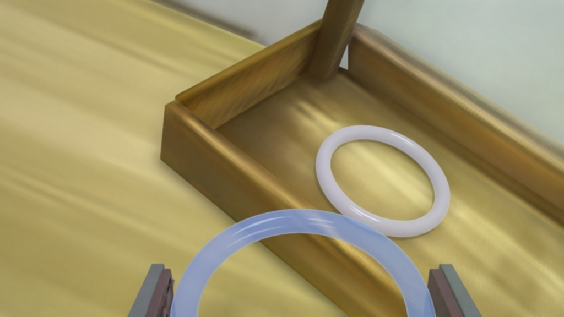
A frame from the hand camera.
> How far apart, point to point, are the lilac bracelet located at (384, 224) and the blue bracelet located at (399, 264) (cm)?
9.2 cm
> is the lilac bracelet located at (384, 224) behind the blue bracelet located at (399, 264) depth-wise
yes
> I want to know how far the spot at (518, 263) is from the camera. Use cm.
25.3 cm
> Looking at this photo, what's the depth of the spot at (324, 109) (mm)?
299 mm
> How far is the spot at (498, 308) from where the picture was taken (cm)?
23.2 cm
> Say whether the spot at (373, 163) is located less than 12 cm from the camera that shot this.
no
